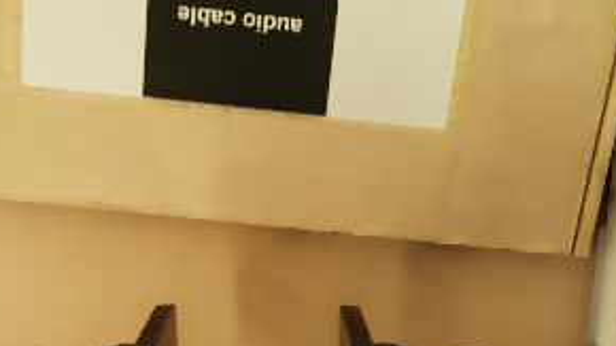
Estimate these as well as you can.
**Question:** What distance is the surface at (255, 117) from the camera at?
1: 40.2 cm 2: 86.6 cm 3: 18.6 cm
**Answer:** 3

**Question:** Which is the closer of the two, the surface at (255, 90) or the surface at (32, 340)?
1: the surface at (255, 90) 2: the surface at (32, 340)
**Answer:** 1

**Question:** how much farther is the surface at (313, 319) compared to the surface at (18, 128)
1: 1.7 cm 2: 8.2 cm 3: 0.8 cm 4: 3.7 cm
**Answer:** 4

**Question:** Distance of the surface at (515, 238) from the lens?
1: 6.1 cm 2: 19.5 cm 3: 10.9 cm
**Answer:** 2

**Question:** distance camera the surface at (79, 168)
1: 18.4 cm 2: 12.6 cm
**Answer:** 1

